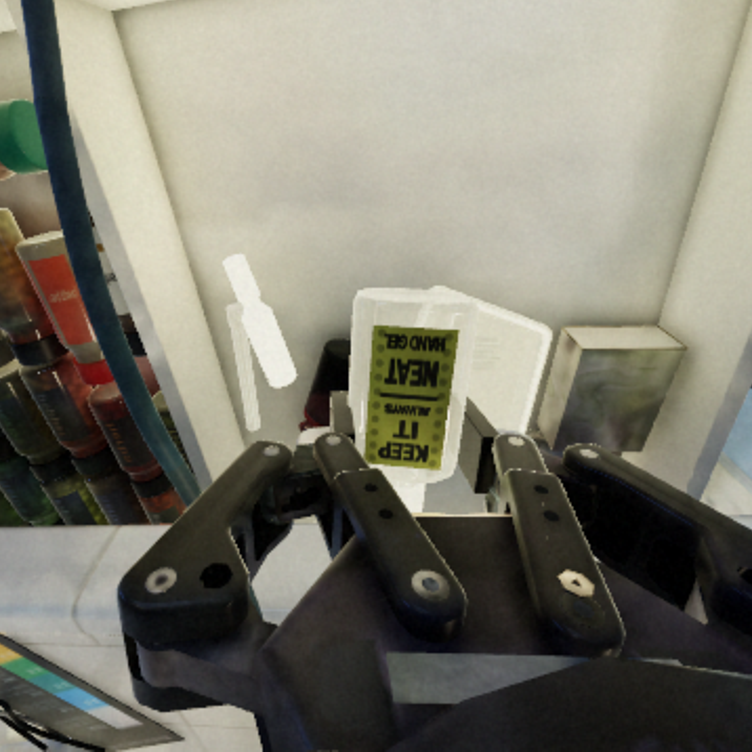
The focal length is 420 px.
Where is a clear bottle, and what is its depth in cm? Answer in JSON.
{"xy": [398, 383], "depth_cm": 14.2}
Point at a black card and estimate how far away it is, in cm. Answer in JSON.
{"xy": [19, 687], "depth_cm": 29.0}
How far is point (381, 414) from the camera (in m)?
0.15
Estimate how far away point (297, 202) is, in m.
0.29
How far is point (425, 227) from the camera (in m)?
0.29
